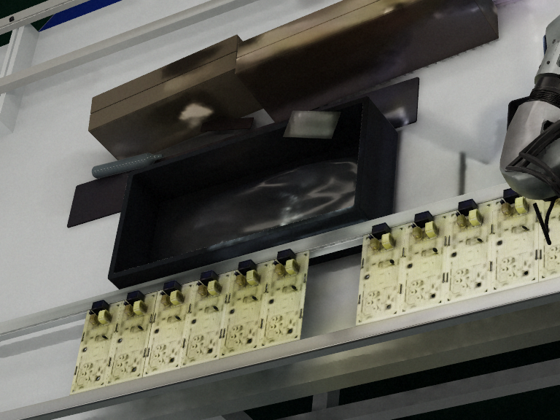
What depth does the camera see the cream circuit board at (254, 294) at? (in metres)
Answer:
Around 2.20 m
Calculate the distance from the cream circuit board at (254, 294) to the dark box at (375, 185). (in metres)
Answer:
Around 0.23 m
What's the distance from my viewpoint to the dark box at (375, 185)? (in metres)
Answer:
Around 2.21 m
